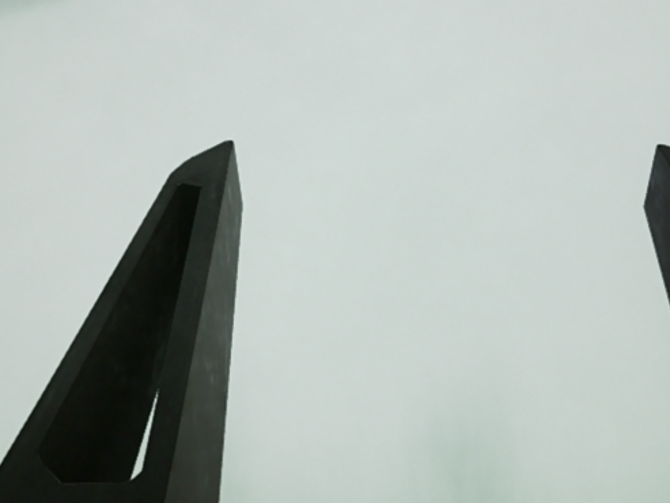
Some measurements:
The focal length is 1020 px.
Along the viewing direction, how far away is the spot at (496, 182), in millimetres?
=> 255 millimetres
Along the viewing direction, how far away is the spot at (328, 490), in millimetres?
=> 229 millimetres
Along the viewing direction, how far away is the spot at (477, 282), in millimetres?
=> 242 millimetres
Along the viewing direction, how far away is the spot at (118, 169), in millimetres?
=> 312 millimetres
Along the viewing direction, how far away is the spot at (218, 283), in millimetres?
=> 106 millimetres
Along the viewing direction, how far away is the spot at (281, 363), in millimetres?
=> 252 millimetres
